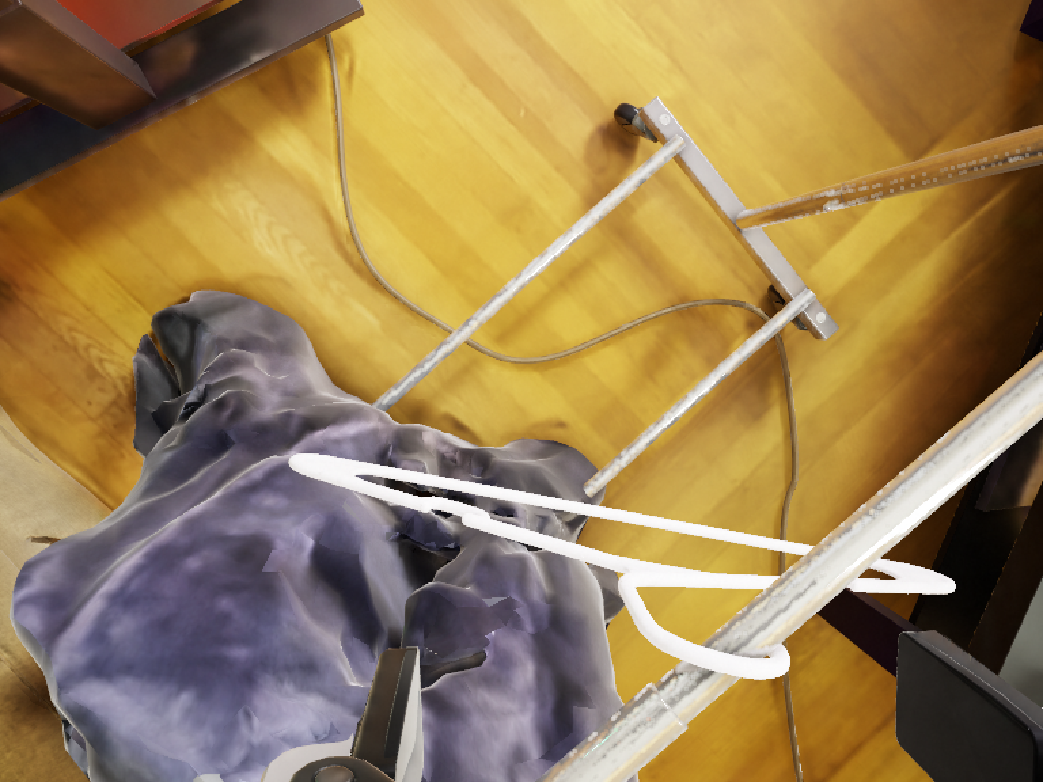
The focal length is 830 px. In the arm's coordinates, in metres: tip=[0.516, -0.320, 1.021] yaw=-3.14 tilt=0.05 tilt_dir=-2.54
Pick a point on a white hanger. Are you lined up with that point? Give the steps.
White hanger: at (322, 466)
Going straight down, the gripper lands at: (480, 368)
Offset right in the image ≈ -0.116 m
Offset up in the image ≈ -0.019 m
Image right, in the arm's axes = (cos(yaw), sin(yaw)) = (cos(-3.14), sin(-3.14)) = (-1.000, -0.002)
Image up, in the arm's axes = (-sin(yaw), cos(yaw)) = (0.002, -1.000)
Move = offset right × image right + offset up × image up = -0.116 × (-1.000, -0.002) + (-0.019) × (0.002, -1.000) = (0.116, 0.019) m
Target = tip + move = (0.516, -0.320) + (0.116, 0.019) = (0.632, -0.301) m
Length of the move = √(0.116² + 0.019²) = 0.118 m
Lined up (within 0.02 m)? 0.118 ≥ 0.02, so no
